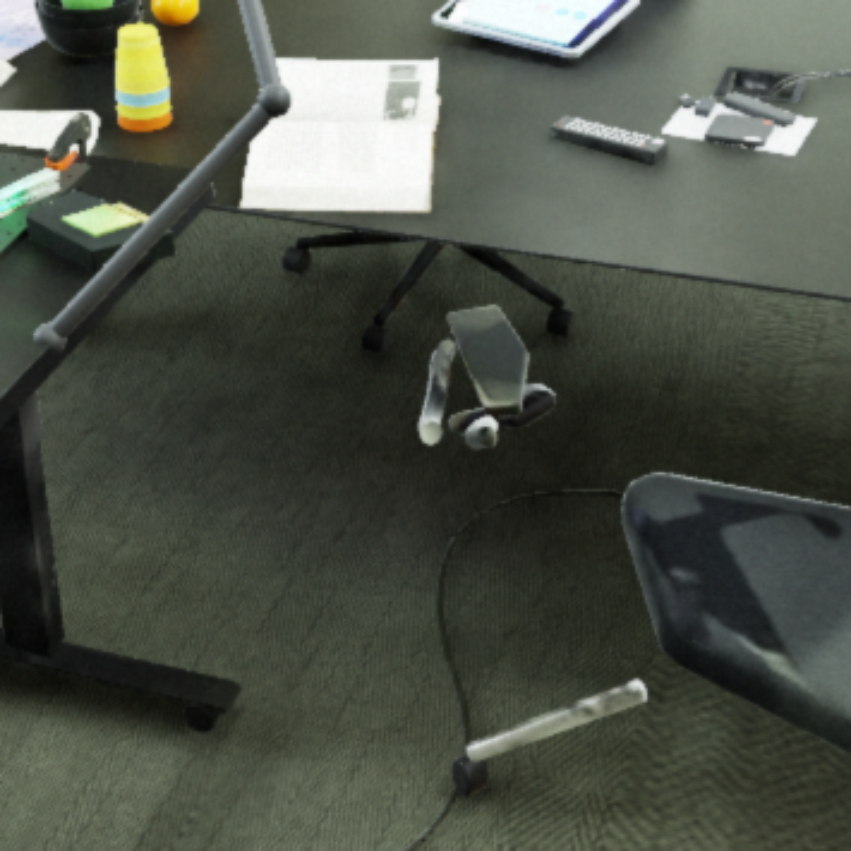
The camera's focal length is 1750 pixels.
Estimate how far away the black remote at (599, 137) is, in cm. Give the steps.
Real size ~ 17.0 cm
Edge pixels: (551, 126), (666, 154)
Size in pixels = sqrt((666 - 551)**2 + (154 - 126)**2) = 118 px
Depth = focal length * real size / size in pixels = 1750 * 17.0 / 118 = 252.1 cm
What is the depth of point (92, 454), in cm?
310.5
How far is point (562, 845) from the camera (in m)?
2.310
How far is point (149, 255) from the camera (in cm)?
194.7
